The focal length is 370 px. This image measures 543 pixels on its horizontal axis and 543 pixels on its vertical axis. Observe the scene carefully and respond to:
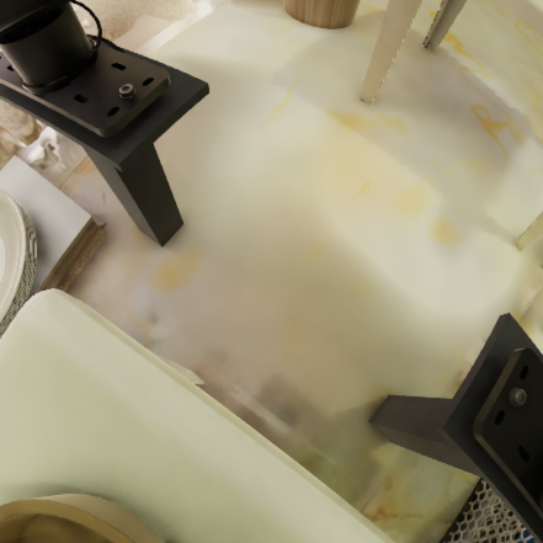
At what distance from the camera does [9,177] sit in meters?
0.58

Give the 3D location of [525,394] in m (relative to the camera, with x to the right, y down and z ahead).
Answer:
(0.162, 0.063, 0.184)

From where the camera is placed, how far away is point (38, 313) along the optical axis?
148mm

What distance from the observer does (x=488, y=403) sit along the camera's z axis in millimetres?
194

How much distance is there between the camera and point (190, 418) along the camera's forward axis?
0.463 ft

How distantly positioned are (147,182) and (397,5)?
0.50m

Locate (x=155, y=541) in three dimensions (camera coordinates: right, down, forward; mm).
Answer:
(-40, 100, 105)

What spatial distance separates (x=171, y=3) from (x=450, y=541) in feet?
3.86

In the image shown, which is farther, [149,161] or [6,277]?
[6,277]

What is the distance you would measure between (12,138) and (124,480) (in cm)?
66.3

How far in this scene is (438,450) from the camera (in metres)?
0.35

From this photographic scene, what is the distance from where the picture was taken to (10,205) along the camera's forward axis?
483 millimetres

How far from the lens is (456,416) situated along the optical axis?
21.4cm

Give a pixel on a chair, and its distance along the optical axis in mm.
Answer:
[403, 14], 487 mm

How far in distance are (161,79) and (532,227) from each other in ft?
2.29

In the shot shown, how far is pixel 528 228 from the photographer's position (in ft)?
2.04

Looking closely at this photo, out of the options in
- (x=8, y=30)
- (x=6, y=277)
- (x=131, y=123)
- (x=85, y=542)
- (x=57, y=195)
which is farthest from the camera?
(x=57, y=195)

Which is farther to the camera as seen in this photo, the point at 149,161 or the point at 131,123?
the point at 149,161
